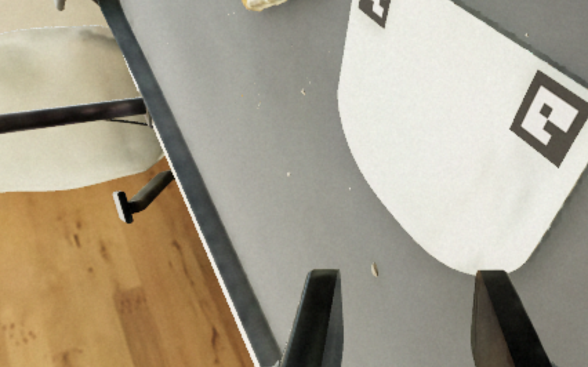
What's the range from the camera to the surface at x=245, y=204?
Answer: 41 centimetres
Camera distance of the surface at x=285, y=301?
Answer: 38 centimetres
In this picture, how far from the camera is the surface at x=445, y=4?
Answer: 14 centimetres
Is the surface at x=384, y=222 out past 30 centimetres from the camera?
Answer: No
